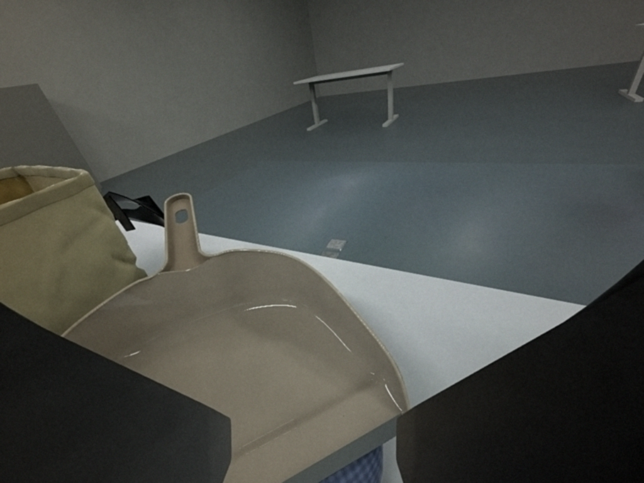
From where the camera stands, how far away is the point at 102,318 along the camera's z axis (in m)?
0.227

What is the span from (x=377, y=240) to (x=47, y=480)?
170.2 centimetres

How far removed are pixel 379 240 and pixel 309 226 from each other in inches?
20.57

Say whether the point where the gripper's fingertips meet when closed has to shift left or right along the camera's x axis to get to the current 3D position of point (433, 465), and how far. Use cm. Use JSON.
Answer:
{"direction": "right", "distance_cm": 2.2}

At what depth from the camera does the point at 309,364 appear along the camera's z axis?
0.218 meters

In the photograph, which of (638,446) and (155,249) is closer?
(638,446)

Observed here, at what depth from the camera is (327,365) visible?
0.215m

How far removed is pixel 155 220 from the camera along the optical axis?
354mm

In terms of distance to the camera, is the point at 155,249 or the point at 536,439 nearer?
the point at 536,439

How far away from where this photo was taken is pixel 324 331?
0.241m

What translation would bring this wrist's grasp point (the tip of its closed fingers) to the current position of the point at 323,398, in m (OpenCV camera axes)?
(0.003, 0.059, 0.122)

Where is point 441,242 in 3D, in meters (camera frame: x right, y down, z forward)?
(0.680, 0.005, 1.576)

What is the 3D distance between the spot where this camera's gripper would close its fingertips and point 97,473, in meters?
0.054

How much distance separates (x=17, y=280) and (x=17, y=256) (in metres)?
0.018

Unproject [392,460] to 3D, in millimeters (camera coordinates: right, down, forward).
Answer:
(51, 156, 198)

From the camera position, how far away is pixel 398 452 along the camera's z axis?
71 mm

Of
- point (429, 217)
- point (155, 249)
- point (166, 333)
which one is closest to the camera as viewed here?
point (166, 333)

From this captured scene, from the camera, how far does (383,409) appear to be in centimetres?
18.1

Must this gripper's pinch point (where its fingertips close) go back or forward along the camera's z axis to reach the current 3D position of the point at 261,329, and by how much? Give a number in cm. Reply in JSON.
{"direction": "forward", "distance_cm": 18.2}

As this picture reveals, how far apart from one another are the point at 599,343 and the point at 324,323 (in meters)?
0.235

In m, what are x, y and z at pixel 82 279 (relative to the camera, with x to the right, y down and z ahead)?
(-0.212, 0.034, 0.246)

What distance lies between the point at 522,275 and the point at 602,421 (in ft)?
5.091

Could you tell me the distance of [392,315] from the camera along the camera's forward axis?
30.5cm

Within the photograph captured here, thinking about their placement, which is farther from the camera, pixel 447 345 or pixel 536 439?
pixel 447 345

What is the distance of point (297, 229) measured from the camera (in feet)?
6.404

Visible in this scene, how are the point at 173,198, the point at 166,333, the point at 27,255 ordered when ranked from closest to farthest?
the point at 27,255 → the point at 166,333 → the point at 173,198

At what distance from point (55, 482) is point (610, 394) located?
0.161 ft
